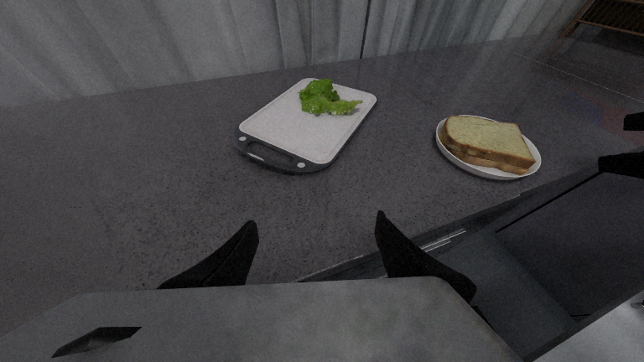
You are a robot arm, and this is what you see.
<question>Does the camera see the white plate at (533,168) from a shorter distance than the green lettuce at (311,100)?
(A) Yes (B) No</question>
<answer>A</answer>
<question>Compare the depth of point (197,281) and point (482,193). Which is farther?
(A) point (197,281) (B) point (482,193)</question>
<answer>B</answer>
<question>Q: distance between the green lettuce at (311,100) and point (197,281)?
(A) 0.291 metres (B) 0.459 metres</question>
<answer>B</answer>
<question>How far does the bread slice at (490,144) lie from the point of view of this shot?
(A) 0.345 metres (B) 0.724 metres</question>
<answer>A</answer>
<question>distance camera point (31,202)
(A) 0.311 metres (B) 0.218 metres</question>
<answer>A</answer>
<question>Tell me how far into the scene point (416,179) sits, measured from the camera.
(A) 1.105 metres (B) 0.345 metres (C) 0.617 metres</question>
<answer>B</answer>
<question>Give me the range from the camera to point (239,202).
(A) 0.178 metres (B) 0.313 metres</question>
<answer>B</answer>
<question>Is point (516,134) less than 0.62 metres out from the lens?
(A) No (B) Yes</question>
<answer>B</answer>
